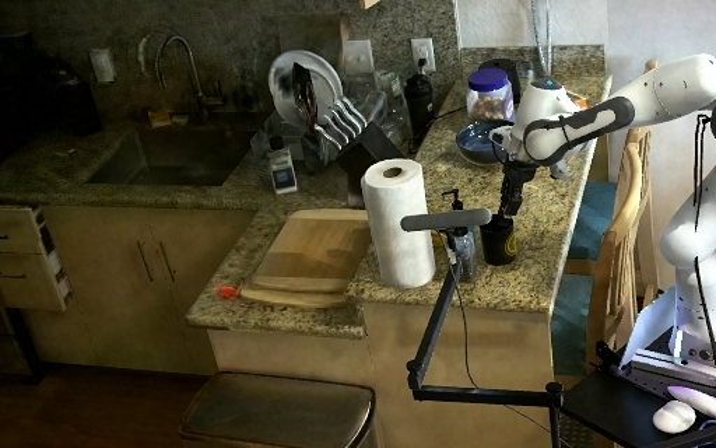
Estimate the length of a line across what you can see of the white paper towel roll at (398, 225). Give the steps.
Actual span ≈ 30.9 cm
Edges: (389, 159), (407, 288)
Span in pixels = √((407 − 389)² + (288 − 159)²) = 130 px
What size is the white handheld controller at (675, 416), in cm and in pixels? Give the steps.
Actual span ≈ 8.7 cm
Edges: (653, 416), (695, 416)
Span in pixels = 695 − 653 = 42 px
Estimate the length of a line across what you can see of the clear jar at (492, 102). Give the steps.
Actual span ≈ 13.7 cm
Edges: (467, 105), (513, 101)
Span in pixels = √((513 − 467)² + (105 − 101)²) = 46 px
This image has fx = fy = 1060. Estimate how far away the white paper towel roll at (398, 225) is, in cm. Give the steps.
Distance = focal length × actual span ÷ span in pixels = 1060 × 30.9 ÷ 130 = 252.0 cm
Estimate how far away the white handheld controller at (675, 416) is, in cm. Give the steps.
Distance = focal length × actual span ÷ span in pixels = 1060 × 8.7 ÷ 42 = 219.6 cm
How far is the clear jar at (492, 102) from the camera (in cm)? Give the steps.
Distance = focal length × actual span ÷ span in pixels = 1060 × 13.7 ÷ 46 = 315.7 cm
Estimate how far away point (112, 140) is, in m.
3.80
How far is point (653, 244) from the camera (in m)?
3.56
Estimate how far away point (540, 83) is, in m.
2.30
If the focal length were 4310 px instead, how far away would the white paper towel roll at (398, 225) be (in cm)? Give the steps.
Distance = focal length × actual span ÷ span in pixels = 4310 × 30.9 ÷ 130 = 1024.5 cm
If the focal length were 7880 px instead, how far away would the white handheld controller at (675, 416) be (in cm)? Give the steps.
Distance = focal length × actual span ÷ span in pixels = 7880 × 8.7 ÷ 42 = 1632.3 cm
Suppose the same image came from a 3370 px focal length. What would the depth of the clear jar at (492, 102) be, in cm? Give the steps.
Distance = focal length × actual span ÷ span in pixels = 3370 × 13.7 ÷ 46 = 1003.7 cm
